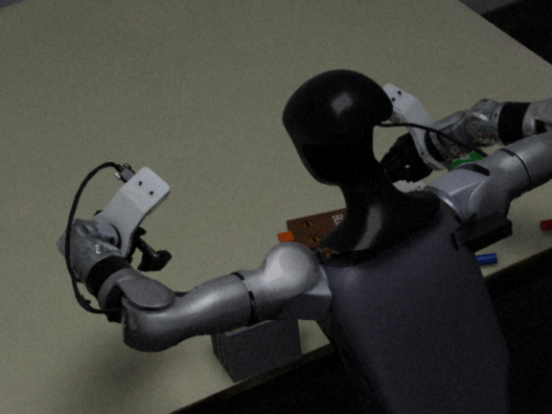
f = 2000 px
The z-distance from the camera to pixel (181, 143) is 10.5 feet.
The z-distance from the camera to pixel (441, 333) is 8.1 feet.
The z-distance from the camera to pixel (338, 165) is 8.2 feet.
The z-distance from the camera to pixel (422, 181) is 10.0 feet.
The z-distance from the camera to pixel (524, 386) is 12.5 feet.
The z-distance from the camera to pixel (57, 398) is 8.9 feet.
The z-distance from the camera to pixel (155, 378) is 8.9 feet.
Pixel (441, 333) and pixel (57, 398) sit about 1.9 feet from each other.
